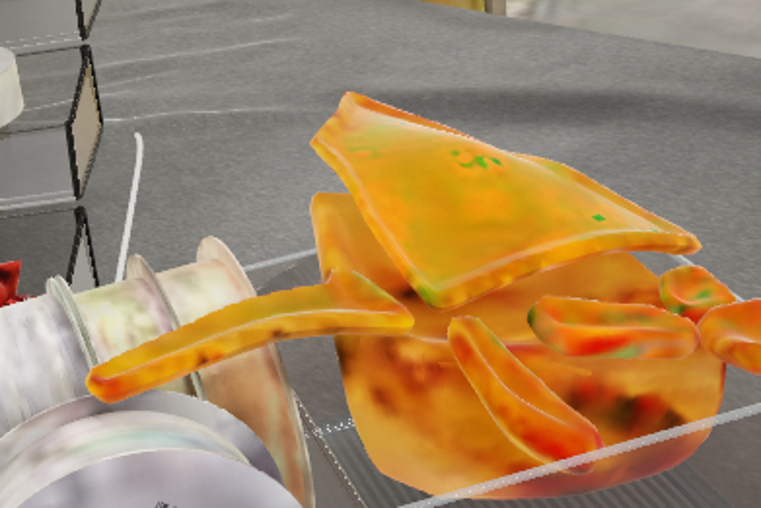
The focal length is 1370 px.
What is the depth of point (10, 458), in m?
0.290
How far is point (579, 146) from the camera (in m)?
0.571
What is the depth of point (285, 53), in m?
0.732
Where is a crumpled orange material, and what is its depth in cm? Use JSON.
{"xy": [532, 364], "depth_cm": 31.2}
